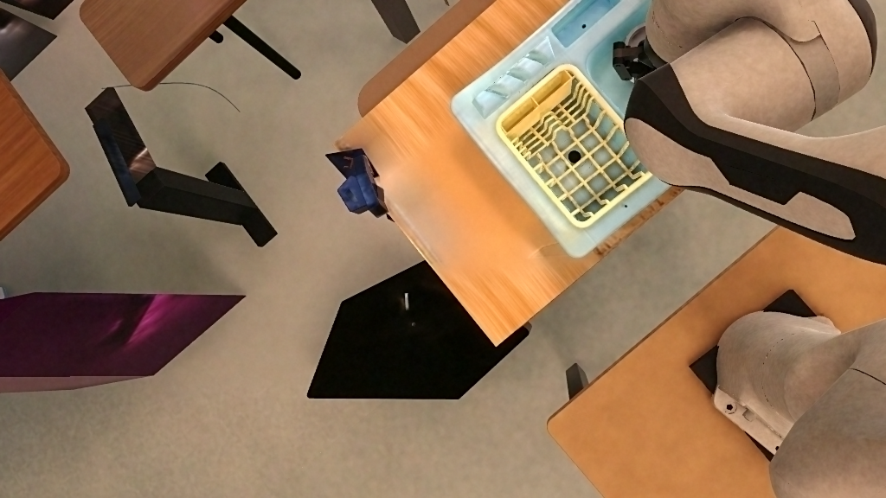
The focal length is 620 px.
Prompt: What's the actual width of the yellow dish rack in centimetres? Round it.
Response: 13 centimeters.

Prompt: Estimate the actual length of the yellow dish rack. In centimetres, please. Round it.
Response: 18 centimeters.

